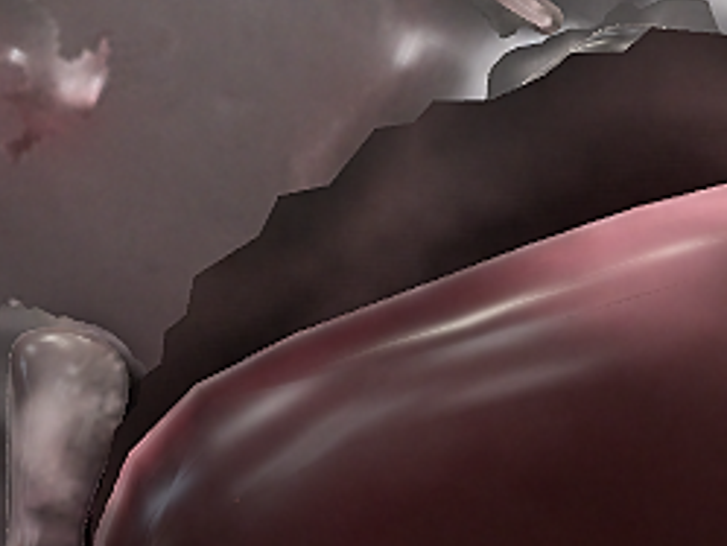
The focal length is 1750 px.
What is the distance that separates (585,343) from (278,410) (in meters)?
0.013

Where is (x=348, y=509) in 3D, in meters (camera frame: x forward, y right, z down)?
(0.072, -0.001, 0.010)

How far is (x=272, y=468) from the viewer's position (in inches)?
2.87

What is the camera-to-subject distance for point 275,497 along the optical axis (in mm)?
73

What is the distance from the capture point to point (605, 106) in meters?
0.079

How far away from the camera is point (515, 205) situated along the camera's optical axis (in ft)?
0.264

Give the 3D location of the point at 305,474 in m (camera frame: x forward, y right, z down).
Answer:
(0.072, -0.002, 0.008)

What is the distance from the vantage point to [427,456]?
0.071 meters

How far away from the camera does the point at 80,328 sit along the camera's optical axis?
34.2 centimetres

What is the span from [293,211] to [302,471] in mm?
15

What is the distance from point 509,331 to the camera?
0.228 ft

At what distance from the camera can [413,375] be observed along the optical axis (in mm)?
71

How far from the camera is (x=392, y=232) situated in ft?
0.267

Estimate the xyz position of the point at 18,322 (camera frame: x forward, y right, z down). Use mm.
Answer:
(346, -66, 10)

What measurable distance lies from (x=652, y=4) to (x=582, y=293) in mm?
244

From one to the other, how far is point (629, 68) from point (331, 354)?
0.063 feet

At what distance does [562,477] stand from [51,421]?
0.906 feet
